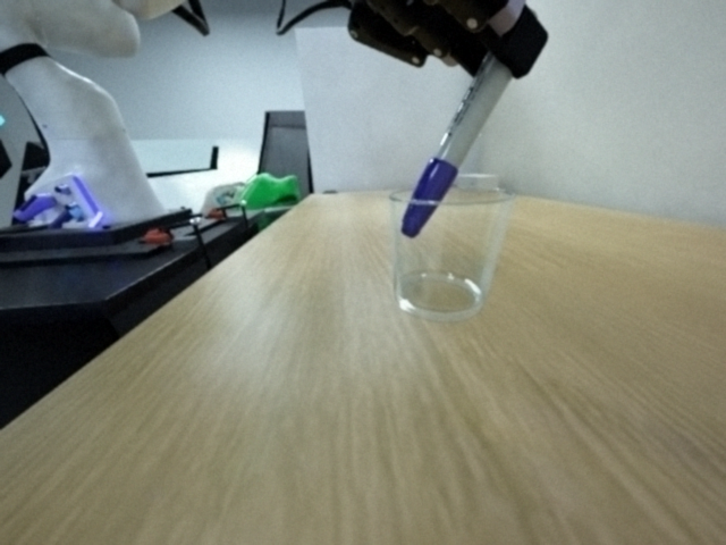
I need to know which of the glass cup at (455, 262) and the point at (621, 453) is farther from the camera.
A: the glass cup at (455, 262) B: the point at (621, 453)
A: the glass cup at (455, 262)
does the camera sit more than 0.087 meters from the marker at (486, 84)
A: No B: Yes
B: Yes
Based on this photo, what's the distance between the point at (605, 265) and the glass cup at (455, 262)?
A: 0.126 meters B: 0.069 meters C: 0.229 meters
C: 0.229 meters
